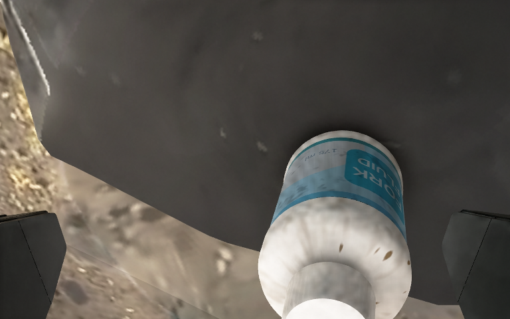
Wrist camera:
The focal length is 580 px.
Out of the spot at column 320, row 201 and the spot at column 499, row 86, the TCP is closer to the spot at column 320, row 201.
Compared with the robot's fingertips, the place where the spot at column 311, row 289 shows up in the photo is lower.
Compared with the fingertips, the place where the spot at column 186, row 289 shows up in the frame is lower.
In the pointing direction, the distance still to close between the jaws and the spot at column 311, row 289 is 1.0 inches.
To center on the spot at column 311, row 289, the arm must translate right.
